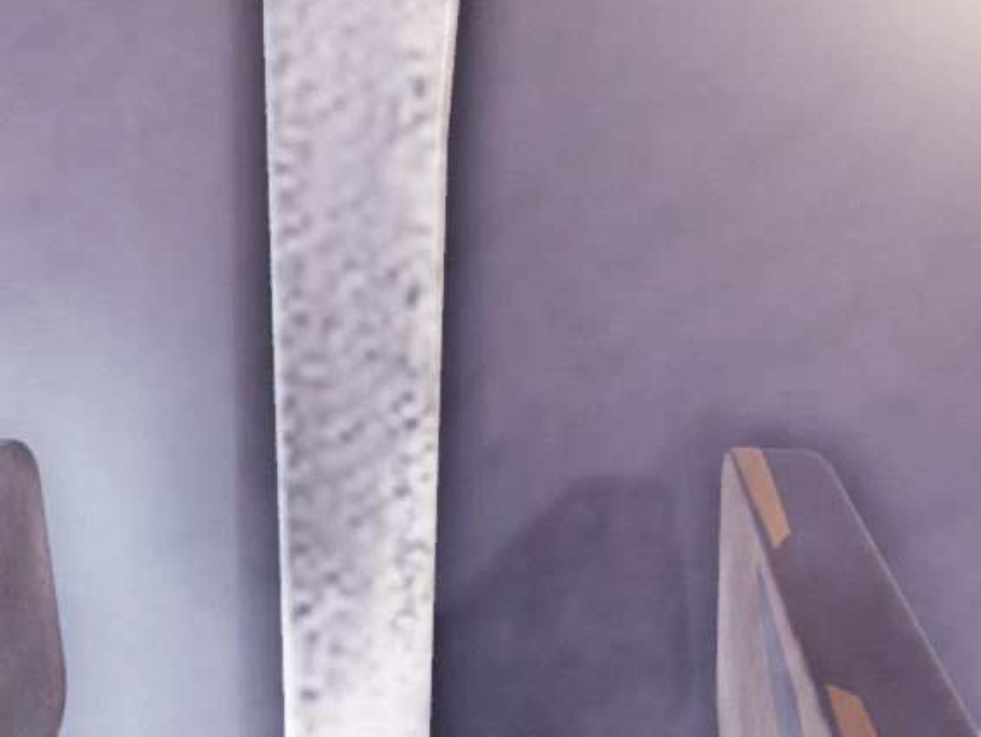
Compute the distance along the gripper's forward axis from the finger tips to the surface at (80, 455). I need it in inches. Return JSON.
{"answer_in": 0.5}
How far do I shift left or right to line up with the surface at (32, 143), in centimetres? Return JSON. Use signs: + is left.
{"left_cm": 2.8}
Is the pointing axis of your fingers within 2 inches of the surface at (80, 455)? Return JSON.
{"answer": true}
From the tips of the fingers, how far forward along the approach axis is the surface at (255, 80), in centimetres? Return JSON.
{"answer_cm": 1.8}
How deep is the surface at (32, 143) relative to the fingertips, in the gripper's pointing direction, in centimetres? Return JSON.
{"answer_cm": 1.7}
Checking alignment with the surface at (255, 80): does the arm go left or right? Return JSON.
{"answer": "left"}
